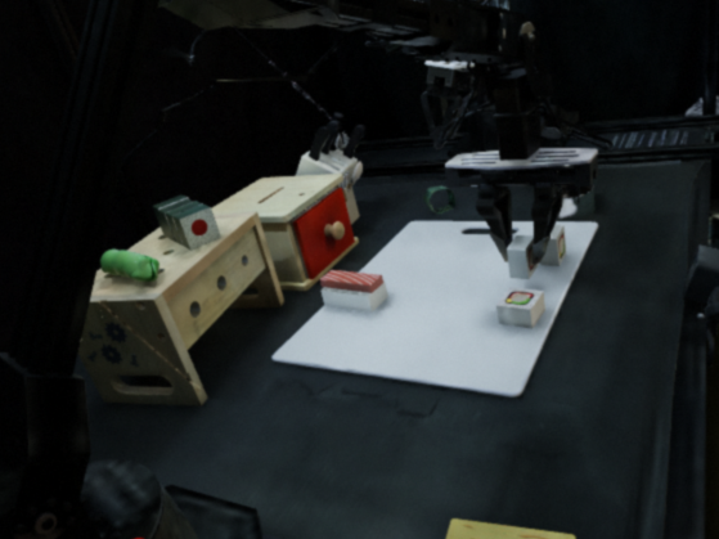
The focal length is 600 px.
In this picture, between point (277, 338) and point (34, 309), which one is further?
point (277, 338)

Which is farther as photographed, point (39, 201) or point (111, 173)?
point (39, 201)

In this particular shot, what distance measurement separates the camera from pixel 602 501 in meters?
0.402

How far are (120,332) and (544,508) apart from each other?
417 millimetres

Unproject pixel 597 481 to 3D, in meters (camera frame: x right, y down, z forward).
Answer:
(0.167, 0.149, 0.418)

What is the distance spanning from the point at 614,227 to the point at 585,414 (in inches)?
14.29

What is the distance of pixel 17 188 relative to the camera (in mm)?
772

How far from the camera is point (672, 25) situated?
101.4 centimetres

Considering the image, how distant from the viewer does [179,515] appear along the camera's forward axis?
373mm

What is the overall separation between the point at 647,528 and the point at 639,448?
0.071 metres

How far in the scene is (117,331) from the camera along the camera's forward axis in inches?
23.36

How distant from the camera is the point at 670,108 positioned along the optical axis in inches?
42.96

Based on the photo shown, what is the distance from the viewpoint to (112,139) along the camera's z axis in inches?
12.31

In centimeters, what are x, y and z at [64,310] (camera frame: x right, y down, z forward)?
(-15.1, 2.1, 31.4)

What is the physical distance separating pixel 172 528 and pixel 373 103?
3.673 ft

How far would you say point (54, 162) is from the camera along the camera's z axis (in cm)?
32.8

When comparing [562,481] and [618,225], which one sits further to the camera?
[618,225]
